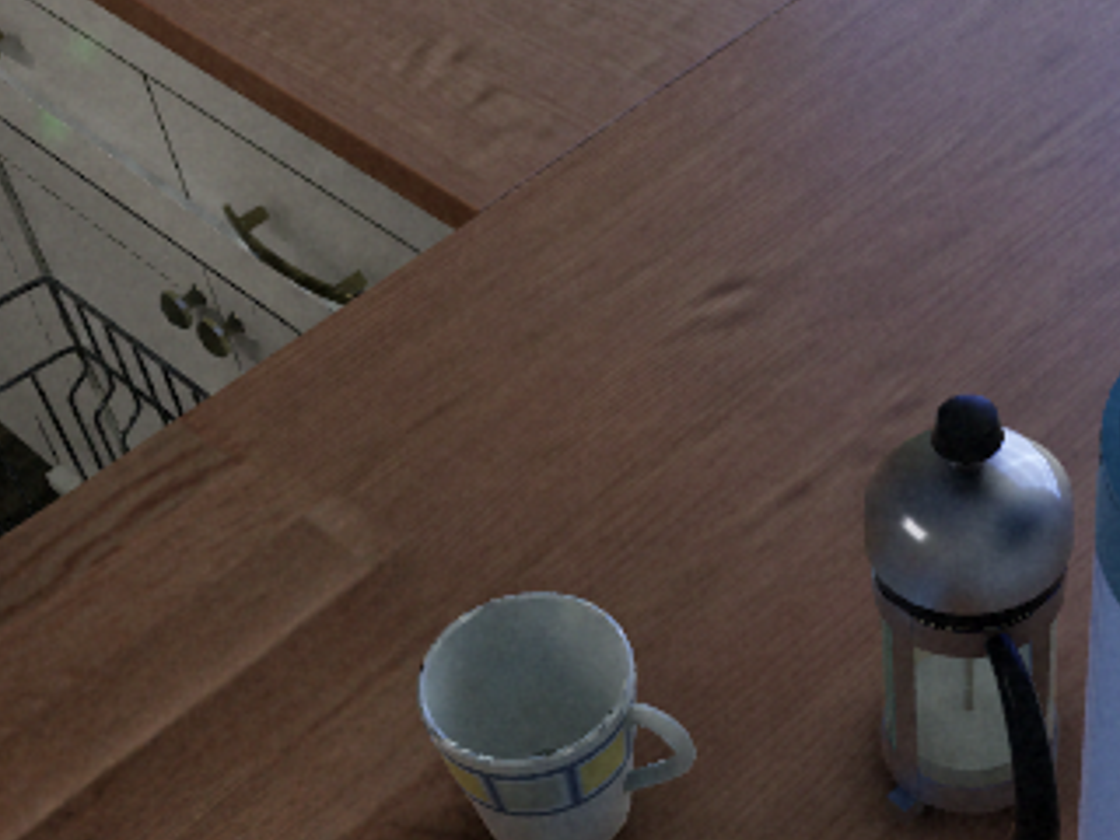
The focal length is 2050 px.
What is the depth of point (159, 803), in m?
0.822
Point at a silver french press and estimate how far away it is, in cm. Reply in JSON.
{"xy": [988, 729], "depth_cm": 73.2}
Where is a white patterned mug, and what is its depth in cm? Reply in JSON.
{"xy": [561, 708], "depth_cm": 79.9}
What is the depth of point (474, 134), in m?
1.097
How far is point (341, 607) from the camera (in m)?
0.882
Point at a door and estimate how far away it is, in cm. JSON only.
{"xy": [253, 337], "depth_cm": 150.4}
